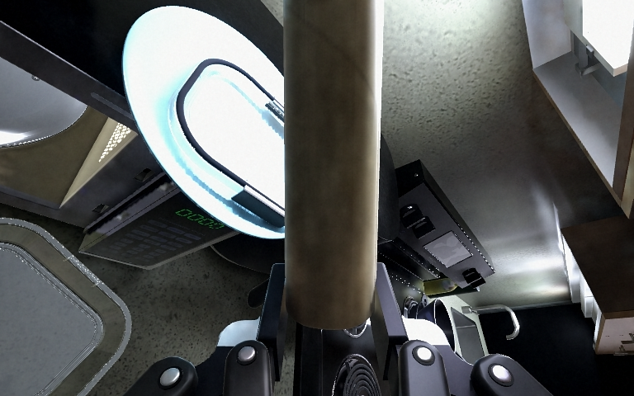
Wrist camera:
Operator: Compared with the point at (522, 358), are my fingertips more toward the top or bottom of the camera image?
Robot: Top
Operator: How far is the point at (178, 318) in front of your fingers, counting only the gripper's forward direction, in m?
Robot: 0.221 meters
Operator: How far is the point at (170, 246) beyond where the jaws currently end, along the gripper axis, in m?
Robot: 0.172 meters
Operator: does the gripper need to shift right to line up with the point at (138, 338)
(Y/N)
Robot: N
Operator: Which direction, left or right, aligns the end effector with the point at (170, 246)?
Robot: Left
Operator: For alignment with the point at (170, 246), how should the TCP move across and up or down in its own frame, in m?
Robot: Left 0.172 meters / down 0.108 meters
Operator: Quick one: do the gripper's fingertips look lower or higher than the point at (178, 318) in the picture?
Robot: Higher
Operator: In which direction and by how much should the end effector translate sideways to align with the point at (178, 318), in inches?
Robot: Left 8.7 inches
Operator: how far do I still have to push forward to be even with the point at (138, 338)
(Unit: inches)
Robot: 6.8 inches
